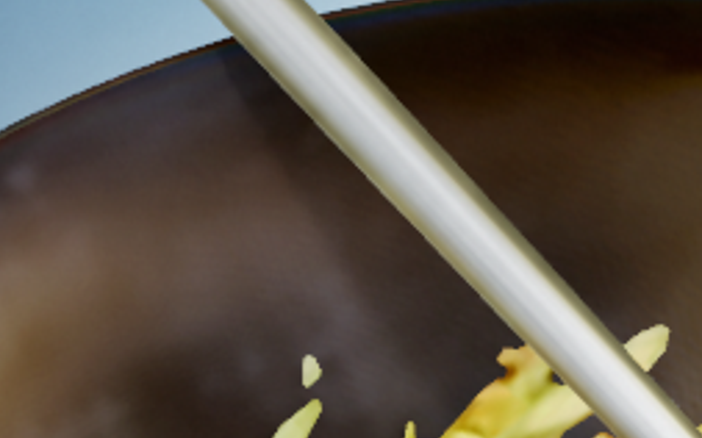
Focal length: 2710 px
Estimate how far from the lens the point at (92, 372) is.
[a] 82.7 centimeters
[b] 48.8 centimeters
a
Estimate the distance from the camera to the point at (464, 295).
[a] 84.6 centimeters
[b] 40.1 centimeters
a
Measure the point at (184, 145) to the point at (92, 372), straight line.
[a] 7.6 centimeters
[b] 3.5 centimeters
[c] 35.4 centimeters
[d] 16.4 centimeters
a
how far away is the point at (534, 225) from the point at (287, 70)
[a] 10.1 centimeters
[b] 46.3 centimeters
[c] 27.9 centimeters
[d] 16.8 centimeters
a
